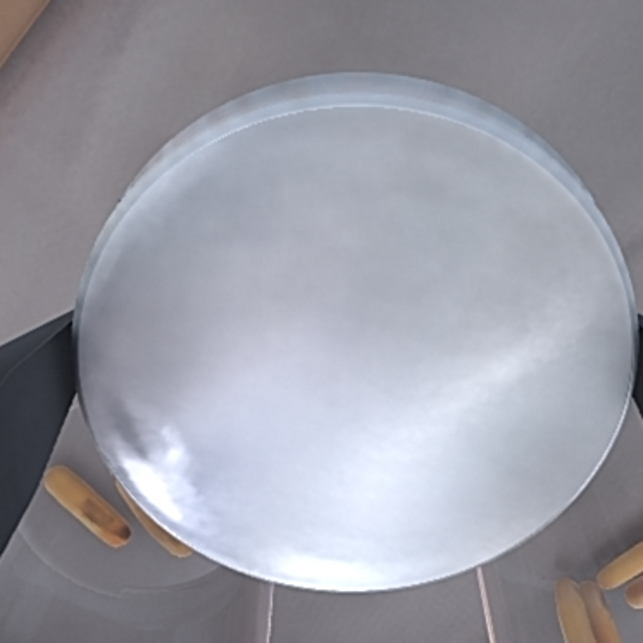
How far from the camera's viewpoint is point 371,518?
134 millimetres

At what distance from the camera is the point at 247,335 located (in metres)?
0.116

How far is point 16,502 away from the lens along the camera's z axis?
0.106m

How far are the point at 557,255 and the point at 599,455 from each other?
39mm

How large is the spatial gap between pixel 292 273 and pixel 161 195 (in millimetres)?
22

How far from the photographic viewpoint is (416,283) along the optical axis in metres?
0.111

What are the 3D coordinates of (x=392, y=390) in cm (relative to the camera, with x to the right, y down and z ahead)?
(1.2, 1.0, 12.1)

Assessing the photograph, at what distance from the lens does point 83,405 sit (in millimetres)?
124

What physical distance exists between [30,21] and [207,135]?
0.108 metres

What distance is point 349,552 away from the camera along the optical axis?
138 millimetres

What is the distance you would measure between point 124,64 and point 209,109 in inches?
0.96

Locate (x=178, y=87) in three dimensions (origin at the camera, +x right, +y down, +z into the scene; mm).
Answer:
(-38, -62, 188)

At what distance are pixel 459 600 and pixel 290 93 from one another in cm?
21.6

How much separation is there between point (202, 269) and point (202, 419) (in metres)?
0.027

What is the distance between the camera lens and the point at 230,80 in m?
0.186

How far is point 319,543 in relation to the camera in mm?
137

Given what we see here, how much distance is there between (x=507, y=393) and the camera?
120 mm

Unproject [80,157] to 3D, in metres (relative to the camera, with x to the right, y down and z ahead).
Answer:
(-0.066, -0.045, 0.198)
